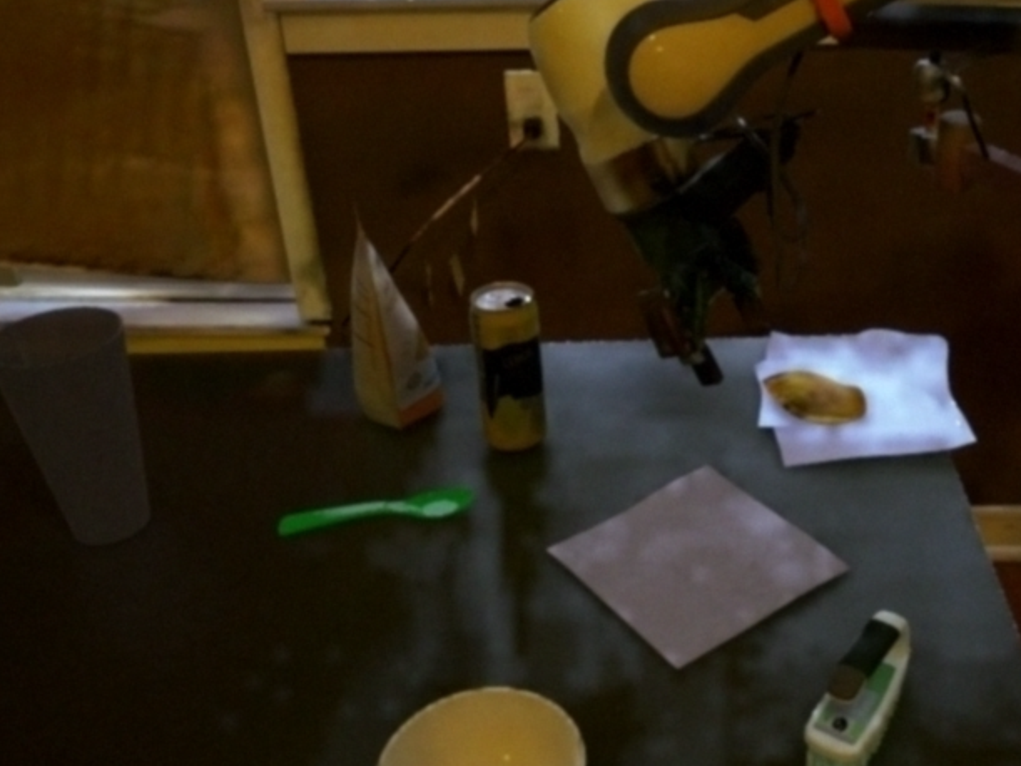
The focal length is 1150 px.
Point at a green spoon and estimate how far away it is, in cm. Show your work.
Pixel: (440, 507)
Opposite edges: (279, 529), (474, 498)
Size in the image = sqrt((474 - 279)^2 + (529 - 498)^2) = 197 px
True size ≈ 15.5 cm
Distance = focal length * true size / size in the image = 1150 * 15.5 / 197 = 90.5 cm
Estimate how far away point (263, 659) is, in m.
0.800
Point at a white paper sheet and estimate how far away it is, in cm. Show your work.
Pixel: (893, 425)
Opposite edges: (762, 400), (947, 381)
Size in the image = sqrt((947 - 762)^2 + (400 - 381)^2) = 186 px
True size ≈ 17.8 cm
Distance = focal length * true size / size in the image = 1150 * 17.8 / 186 = 110.1 cm
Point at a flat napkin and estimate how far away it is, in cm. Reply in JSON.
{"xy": [655, 562], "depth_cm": 87.8}
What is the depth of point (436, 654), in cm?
80.1
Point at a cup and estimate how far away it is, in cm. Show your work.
Pixel: (67, 420)
Opposite edges: (40, 312), (146, 523)
Size in the image = sqrt((146 - 40)^2 + (523 - 312)^2) = 236 px
True size ≈ 18.5 cm
Distance = focal length * true size / size in the image = 1150 * 18.5 / 236 = 90.1 cm
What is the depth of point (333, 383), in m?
1.131
